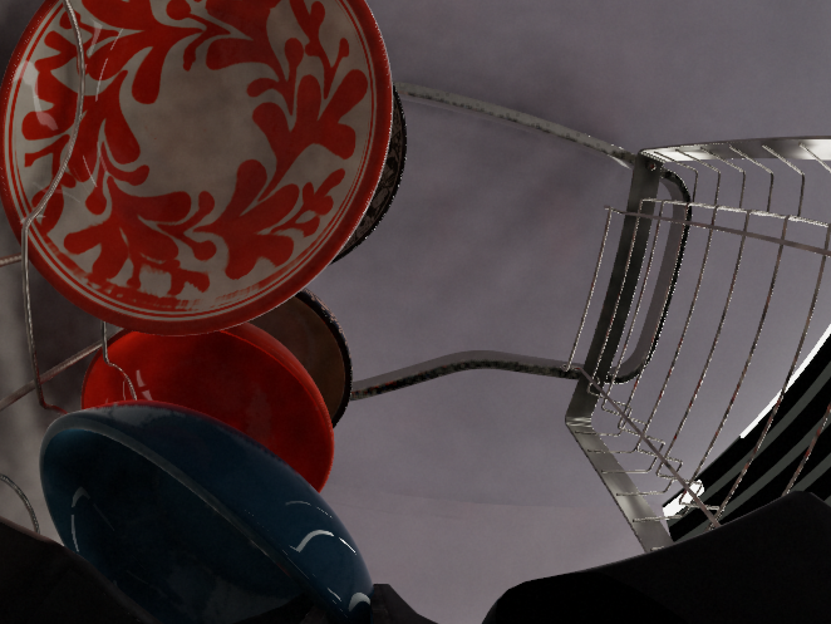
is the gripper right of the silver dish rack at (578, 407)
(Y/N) N.
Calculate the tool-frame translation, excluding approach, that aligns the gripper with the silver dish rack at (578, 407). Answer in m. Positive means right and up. 0.197, -0.072
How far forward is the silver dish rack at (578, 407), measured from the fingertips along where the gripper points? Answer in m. 0.223
